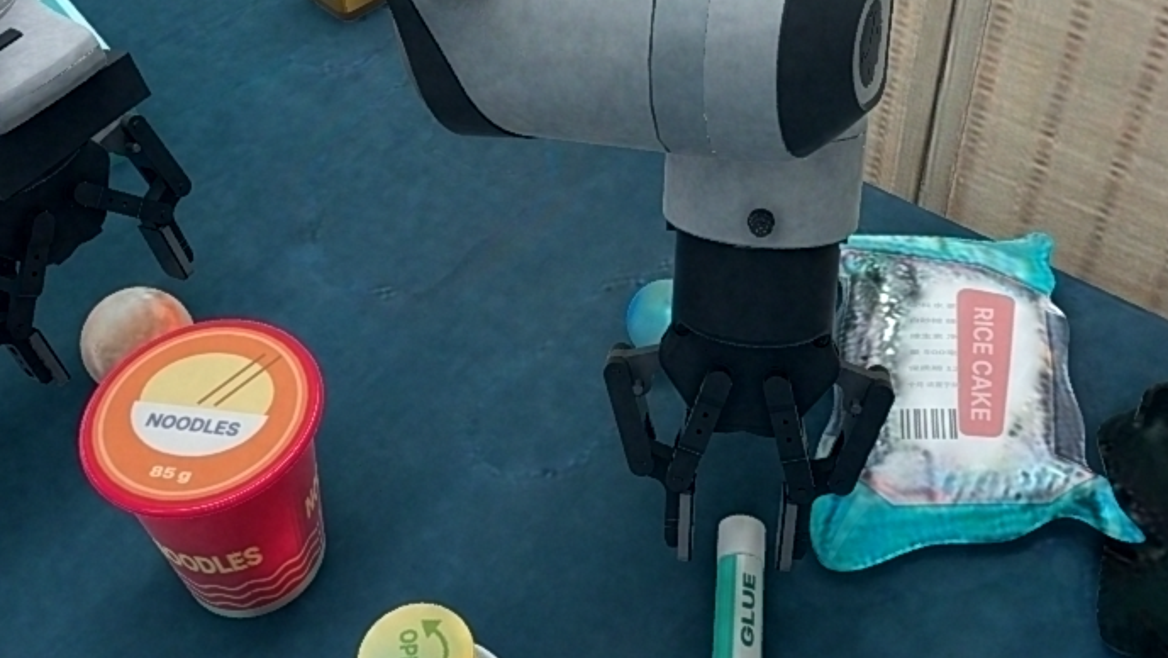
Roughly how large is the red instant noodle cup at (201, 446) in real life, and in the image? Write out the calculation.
Physical size ≈ 14.5 cm
Endpoints: (200, 322), (203, 606)
Size in pixels = √((203 − 200)² + (606 − 322)²) = 284 px
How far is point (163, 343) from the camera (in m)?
0.625
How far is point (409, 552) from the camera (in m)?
0.681
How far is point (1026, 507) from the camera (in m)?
0.665
